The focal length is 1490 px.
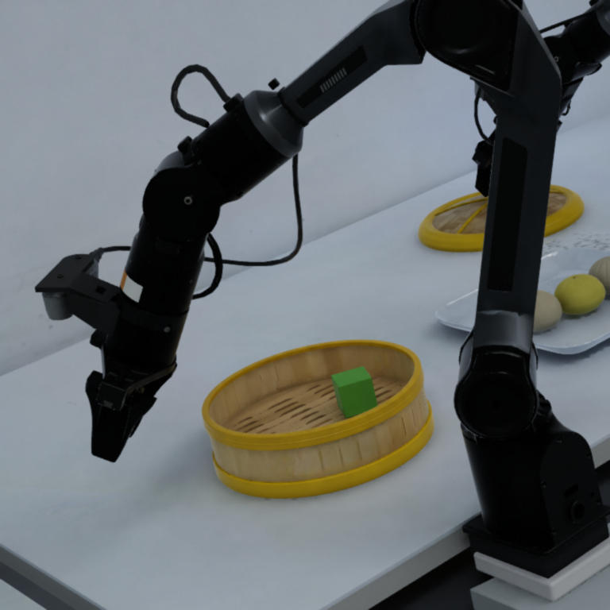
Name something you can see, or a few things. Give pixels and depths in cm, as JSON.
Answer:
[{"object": "steamer basket", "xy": [297, 412], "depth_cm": 143.5}, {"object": "green cube", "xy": [353, 395], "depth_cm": 138.9}, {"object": "yellow steamed bun", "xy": [578, 291], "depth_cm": 154.1}]

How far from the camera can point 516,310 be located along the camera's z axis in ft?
3.636

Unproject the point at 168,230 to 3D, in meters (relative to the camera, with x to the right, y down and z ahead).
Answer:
(-0.102, -0.056, 1.115)

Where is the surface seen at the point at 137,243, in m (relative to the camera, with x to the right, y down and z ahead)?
(-0.129, -0.047, 1.139)

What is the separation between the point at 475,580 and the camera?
1.231 meters

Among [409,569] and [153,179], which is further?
[409,569]

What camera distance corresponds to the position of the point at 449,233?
188.0cm

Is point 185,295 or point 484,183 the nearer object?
point 185,295

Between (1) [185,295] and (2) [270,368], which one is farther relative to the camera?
(2) [270,368]

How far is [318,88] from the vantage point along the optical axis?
1.075 meters

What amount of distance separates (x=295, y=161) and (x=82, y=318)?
0.683ft

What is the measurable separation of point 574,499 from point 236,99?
1.301ft

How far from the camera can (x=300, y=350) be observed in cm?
148.4

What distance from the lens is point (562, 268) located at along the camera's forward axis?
5.574 ft

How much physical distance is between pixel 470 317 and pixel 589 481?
49.5cm

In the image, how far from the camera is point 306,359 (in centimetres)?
149.0

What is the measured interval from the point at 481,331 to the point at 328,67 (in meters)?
0.224

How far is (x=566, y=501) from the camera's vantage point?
113.0 centimetres
